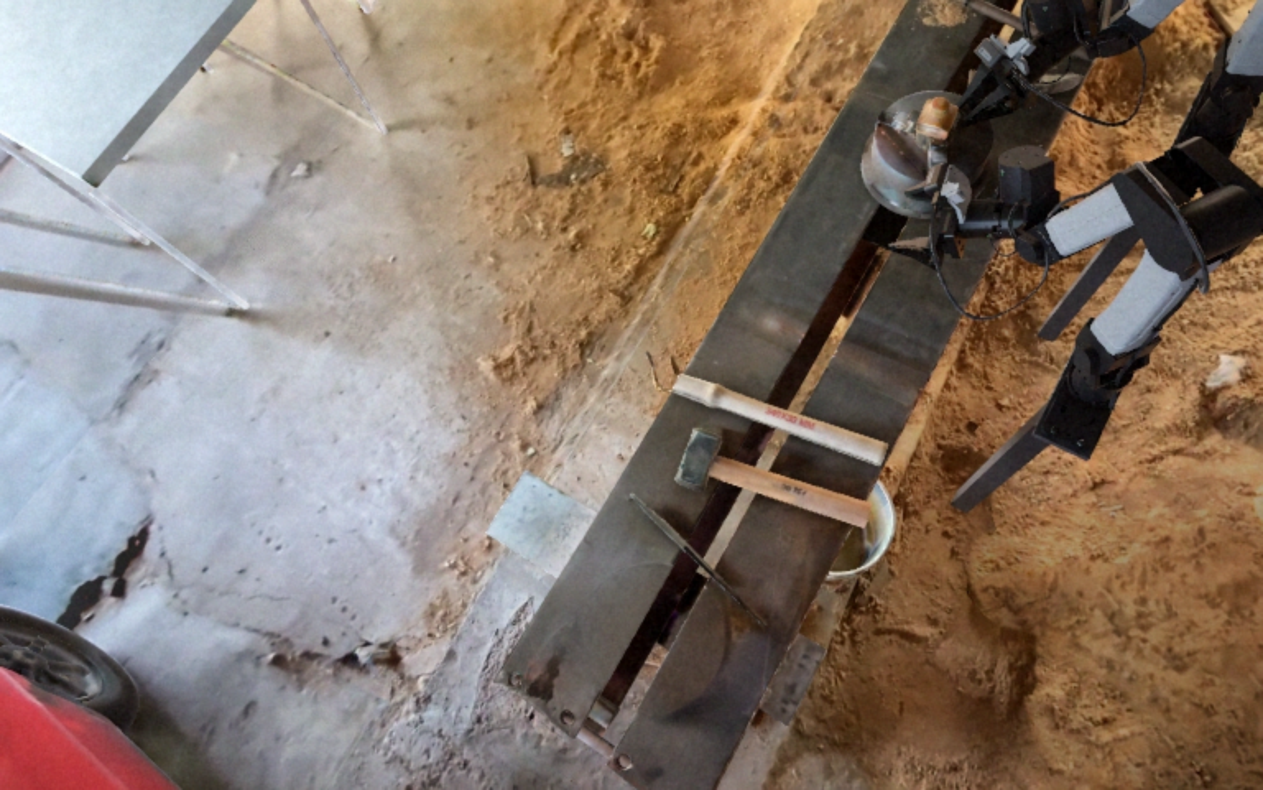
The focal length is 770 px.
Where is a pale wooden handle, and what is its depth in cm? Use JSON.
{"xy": [734, 404], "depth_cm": 119.2}
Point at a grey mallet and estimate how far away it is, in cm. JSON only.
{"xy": [698, 461], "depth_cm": 114.8}
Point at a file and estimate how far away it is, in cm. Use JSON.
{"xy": [684, 543], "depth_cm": 114.5}
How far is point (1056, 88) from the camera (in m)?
1.292
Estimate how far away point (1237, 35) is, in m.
1.083
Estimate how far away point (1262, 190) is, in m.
0.765
